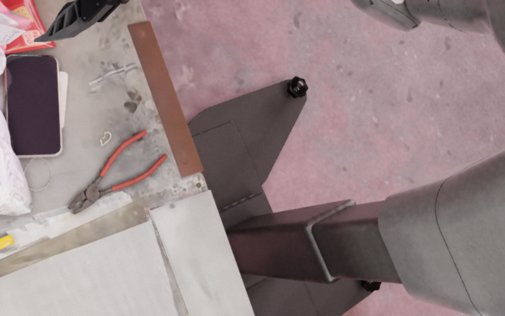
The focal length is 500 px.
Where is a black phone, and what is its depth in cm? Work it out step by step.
Pixel: (27, 135)
Endpoints: (30, 54), (35, 157)
Span in pixels = √((35 − 30)² + (157 − 54)²) = 103 px
Actual span ≈ 15.0 cm
Distance = focal length × actual span ÷ span in pixels = 500 × 15.0 ÷ 103 = 72.8 cm
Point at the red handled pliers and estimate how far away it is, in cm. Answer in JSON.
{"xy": [93, 190], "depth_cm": 72.8}
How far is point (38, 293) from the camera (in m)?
0.687
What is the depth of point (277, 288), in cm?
142.6
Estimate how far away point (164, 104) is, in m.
0.797
